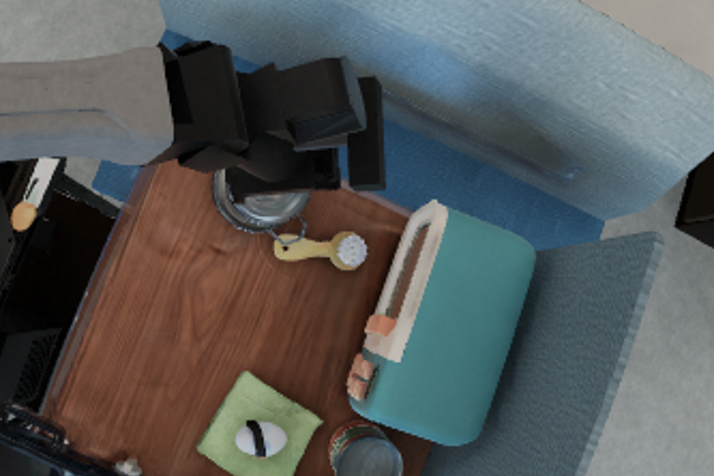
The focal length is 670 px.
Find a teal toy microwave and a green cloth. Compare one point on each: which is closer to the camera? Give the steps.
Teal toy microwave: pixel (457, 307), depth ≈ 59.9 cm
Green cloth: pixel (258, 472), depth ≈ 70.9 cm
Depths: 59.9 < 70.9
Closer: teal toy microwave
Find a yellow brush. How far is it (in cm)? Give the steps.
Pixel: (344, 247)
Opposite edges: (274, 250), (366, 250)
Size in the image = 366 − 274 = 92 px
Real size ≈ 10.0 cm
Distance from the camera = focal length × real size ÷ size in the image = 670 × 10.0 ÷ 92 = 72.8 cm
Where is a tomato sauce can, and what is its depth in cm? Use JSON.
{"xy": [365, 447], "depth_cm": 65.8}
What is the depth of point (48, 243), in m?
1.211
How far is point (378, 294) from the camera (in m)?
0.745
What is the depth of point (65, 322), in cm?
124.0
